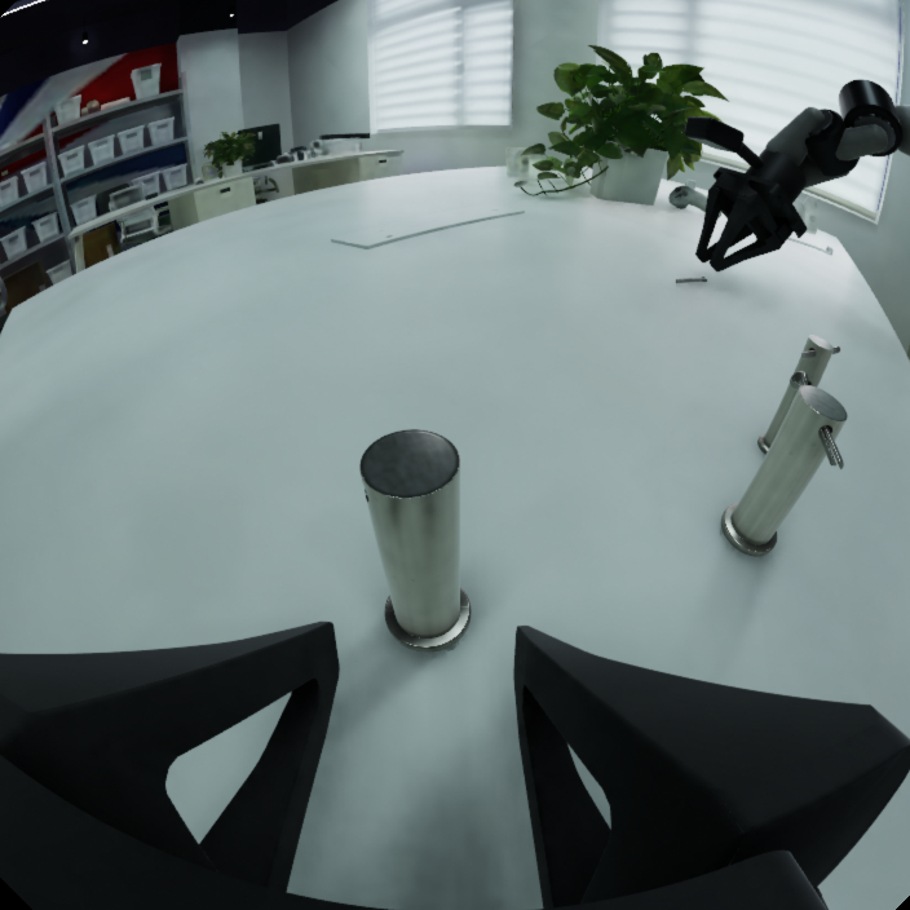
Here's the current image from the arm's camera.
In the direction the gripper is pointing, how far off is the surface at (x=689, y=405)?
1: 13.0 cm 2: 6.5 cm
Answer: 1
In the direction the gripper is pointing, how far off is the surface at (x=681, y=326)?
1: 21.5 cm 2: 13.9 cm
Answer: 1
In the direction the gripper is pointing, how far off is the surface at (x=287, y=261)?
1: 59.0 cm 2: 20.1 cm 3: 34.4 cm 4: 11.7 cm
Answer: 3
how to center the jaws on the surface at (x=287, y=261)? left or right, up or down, how much
1: 17.8 cm to the left, then 20.2 cm up 2: 17.8 cm to the left, then 20.2 cm down 3: 17.8 cm to the right, then 20.2 cm down 4: 17.8 cm to the right, then 20.2 cm up
Answer: 1
